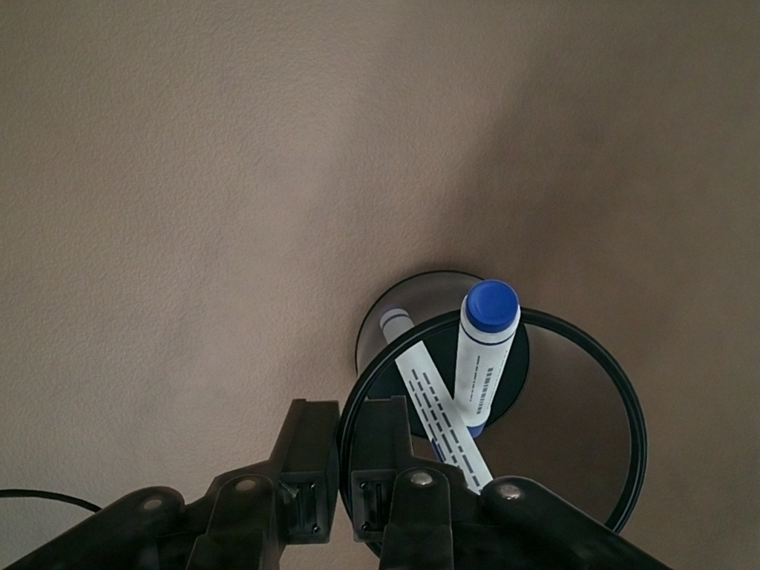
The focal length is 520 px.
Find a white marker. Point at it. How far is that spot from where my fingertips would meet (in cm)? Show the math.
Where the fingertips would meet: at (349, 428), depth ≈ 17.3 cm
White marker: at (487, 321), depth ≈ 11.4 cm
Forward = object depth − fingertip depth = 11.4 − 17.3 = -5.9 cm
Right of the fingertips ≈ 3.3 cm
Down from the fingertips ≈ -3.9 cm
Total distance = √(forward² + right² + down²) = √((-5.9)² + 3.3² + (-3.9)²) = 7.8 cm
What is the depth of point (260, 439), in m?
0.254
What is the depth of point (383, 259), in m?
0.240
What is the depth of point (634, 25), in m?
0.224
